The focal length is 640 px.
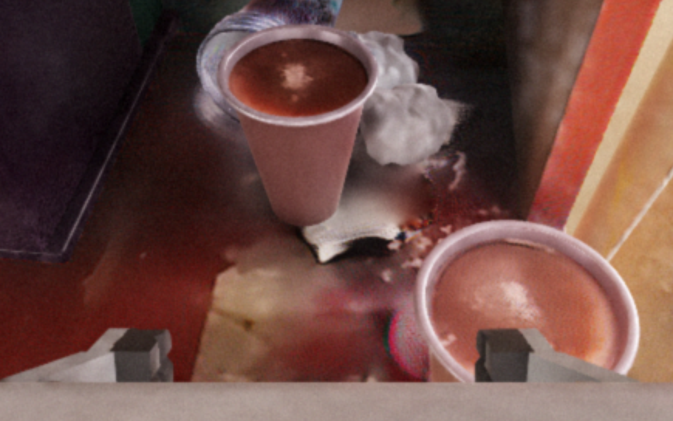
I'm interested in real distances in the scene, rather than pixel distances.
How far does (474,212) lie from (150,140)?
255 millimetres

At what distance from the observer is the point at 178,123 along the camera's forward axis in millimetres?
516

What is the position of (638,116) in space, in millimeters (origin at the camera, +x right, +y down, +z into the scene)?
(260, -80, 550)

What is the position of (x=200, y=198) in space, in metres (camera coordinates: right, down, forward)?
(-0.098, -0.008, 0.462)

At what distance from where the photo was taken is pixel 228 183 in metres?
0.472

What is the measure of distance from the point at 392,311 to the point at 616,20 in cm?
20.5

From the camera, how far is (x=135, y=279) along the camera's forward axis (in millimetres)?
415

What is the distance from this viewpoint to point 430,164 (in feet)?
1.592

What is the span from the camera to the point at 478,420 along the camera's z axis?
0.096m

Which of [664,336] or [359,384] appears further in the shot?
[664,336]

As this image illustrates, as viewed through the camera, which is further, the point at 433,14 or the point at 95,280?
the point at 433,14

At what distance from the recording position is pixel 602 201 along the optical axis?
1.983 feet

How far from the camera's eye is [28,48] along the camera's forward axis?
0.378 m

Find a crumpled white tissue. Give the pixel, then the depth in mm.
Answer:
[406,110], 474 mm

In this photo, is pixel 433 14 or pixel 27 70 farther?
pixel 433 14

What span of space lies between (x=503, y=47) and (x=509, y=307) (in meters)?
0.373

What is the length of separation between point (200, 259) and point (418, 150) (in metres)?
0.176

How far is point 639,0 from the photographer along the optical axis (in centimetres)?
31.3
